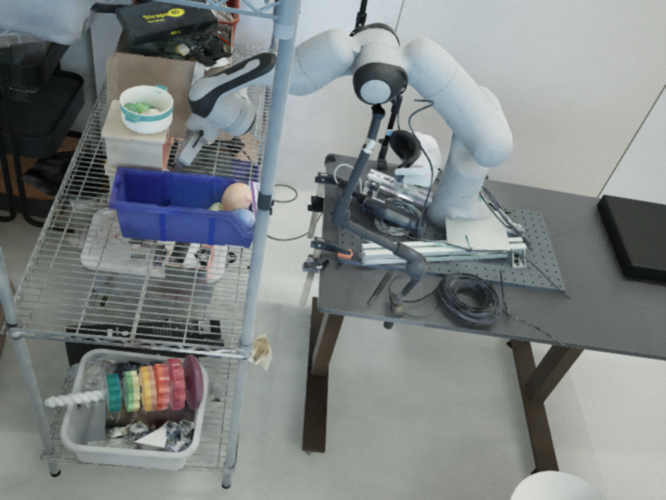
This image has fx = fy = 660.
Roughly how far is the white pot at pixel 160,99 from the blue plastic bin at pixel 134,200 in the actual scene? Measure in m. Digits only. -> 0.27
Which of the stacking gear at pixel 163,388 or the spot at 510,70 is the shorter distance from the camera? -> stacking gear at pixel 163,388
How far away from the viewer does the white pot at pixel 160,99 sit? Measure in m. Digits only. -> 1.65
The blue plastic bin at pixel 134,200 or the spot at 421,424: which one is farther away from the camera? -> spot at 421,424
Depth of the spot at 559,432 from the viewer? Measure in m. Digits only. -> 2.32
